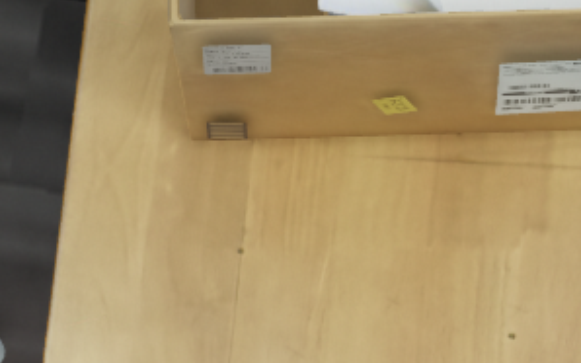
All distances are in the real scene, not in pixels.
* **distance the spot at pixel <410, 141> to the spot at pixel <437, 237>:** 0.08 metres
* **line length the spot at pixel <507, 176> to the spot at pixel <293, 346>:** 0.23 metres
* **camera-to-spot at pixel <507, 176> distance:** 2.56 metres
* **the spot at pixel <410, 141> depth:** 2.57 metres
